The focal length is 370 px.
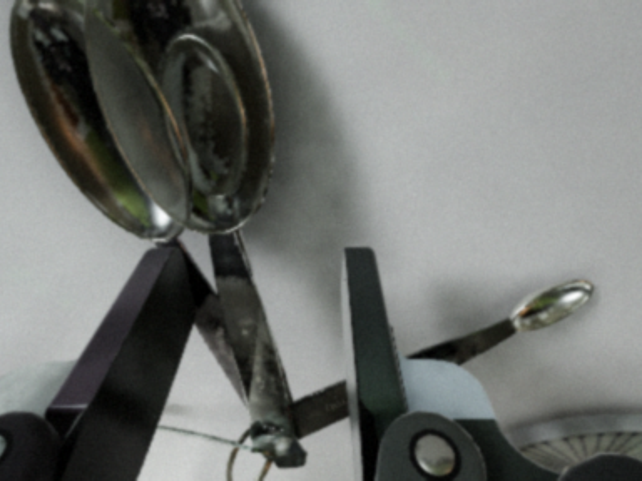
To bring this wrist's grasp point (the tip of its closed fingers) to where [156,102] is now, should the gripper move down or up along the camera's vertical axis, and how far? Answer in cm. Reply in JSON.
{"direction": "up", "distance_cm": 3.6}

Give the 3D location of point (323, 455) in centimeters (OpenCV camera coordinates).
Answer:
(0.1, 12.4, 21.4)

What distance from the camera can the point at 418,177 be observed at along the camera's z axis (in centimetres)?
8.7

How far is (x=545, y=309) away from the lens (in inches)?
4.26

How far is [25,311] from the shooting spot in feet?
0.444

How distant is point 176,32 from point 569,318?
13.3 centimetres

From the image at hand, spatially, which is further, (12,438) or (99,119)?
(99,119)

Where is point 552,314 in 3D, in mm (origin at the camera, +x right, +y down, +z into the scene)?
(67, 21, 107)

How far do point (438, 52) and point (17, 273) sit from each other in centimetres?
13.9

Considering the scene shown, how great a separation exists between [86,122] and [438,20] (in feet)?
0.235

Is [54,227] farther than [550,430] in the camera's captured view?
No

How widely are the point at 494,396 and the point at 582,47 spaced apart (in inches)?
5.35

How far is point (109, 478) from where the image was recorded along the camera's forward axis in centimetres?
5.4

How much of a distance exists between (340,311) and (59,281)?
9.3 centimetres

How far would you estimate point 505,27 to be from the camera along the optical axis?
66 mm

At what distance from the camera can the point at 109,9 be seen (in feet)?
0.202

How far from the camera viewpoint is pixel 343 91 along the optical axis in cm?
7.5

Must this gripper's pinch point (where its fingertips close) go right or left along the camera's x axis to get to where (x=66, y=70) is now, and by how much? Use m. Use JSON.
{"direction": "left", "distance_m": 0.036}

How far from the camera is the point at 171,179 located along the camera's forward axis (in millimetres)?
78

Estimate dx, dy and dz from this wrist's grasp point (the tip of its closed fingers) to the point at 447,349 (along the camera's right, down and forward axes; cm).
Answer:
(4.9, 2.3, 1.9)

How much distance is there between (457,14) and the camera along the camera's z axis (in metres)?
0.065

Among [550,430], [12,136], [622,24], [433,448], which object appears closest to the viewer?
[433,448]

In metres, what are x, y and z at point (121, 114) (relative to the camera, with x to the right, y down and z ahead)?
(-0.037, -0.024, 0.069)

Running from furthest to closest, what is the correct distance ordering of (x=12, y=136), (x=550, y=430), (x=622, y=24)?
1. (x=550, y=430)
2. (x=12, y=136)
3. (x=622, y=24)

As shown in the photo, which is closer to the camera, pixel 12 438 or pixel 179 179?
pixel 12 438

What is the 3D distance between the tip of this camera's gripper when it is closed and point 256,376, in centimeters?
3.4
